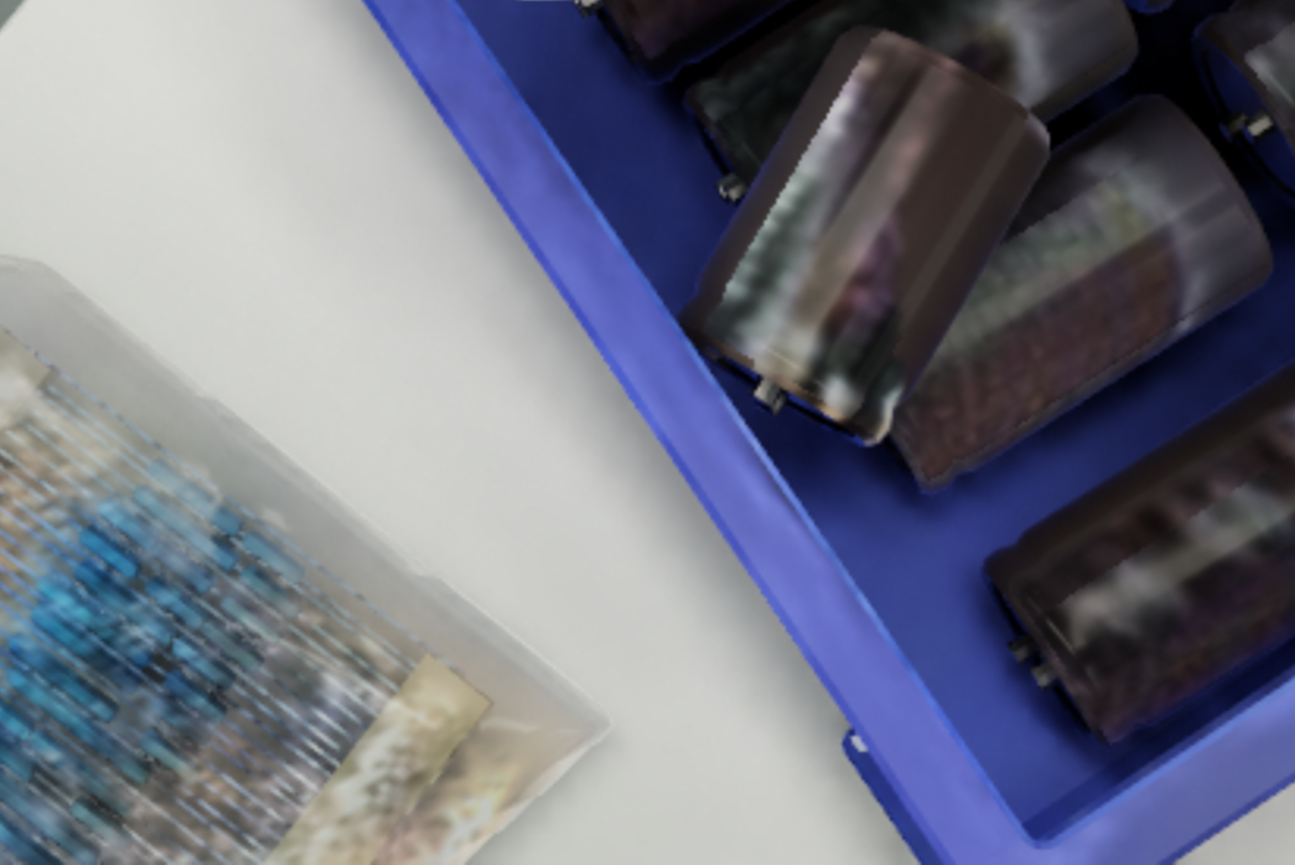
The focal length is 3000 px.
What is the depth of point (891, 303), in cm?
32.9
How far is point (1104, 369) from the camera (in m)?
0.36
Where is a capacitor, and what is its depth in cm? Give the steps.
Location: (1133, 608)
Edge pixels: (1141, 456), (1267, 654)
Size in the image = sqrt((1267 - 1141)^2 + (654 - 456)^2) = 235 px
Physical size ≈ 2.7 cm
Distance from the camera = focal length * physical size / size in the image = 3000 * 2.7 / 235 = 34.5 cm
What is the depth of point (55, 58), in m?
0.40
